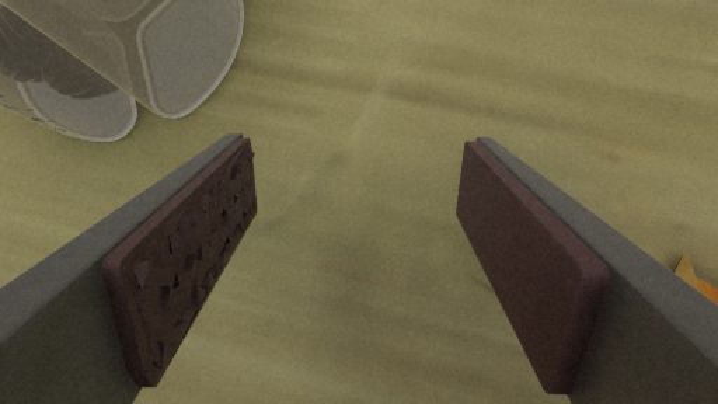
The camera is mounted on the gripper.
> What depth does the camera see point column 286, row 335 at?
15.7 cm
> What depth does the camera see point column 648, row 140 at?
16.3 cm
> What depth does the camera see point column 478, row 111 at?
17.2 cm
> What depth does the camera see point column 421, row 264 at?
15.9 cm
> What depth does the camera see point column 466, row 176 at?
8.9 cm
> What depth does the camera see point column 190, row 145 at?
18.1 cm
